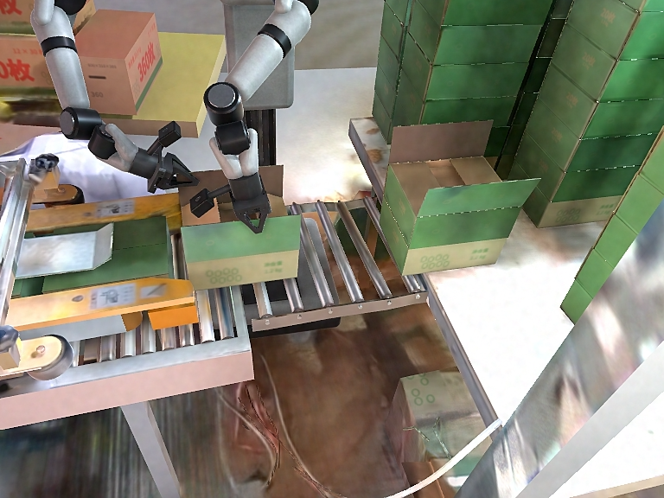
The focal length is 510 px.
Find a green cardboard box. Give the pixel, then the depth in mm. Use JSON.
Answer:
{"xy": [616, 237], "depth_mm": 941}

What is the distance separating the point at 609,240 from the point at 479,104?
467 millimetres

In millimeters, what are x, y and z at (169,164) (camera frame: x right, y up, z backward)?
(-338, 175, -1056)

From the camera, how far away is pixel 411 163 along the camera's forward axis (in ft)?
3.807

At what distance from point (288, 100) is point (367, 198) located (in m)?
0.341

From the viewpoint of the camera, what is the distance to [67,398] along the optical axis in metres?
0.972

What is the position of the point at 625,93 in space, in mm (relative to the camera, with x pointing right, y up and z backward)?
(604, 319, -1049)

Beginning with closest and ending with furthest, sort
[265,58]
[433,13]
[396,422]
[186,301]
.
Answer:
[265,58] → [186,301] → [433,13] → [396,422]

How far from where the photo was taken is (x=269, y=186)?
1188 mm

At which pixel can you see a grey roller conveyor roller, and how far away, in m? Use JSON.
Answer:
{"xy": [307, 244], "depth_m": 1.252}

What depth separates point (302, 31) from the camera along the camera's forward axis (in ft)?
3.121

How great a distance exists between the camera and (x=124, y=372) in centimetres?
97.2

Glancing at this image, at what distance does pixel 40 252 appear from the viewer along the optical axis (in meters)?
1.043

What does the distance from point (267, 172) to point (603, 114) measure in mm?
732

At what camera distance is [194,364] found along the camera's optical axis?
100.2 centimetres

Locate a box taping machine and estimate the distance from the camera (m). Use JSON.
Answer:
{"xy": [55, 322], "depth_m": 0.948}

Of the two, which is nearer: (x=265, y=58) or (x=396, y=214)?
(x=265, y=58)

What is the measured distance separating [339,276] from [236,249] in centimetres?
110.6

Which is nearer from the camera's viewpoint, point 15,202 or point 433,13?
point 15,202

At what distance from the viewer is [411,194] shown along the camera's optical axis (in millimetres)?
1079
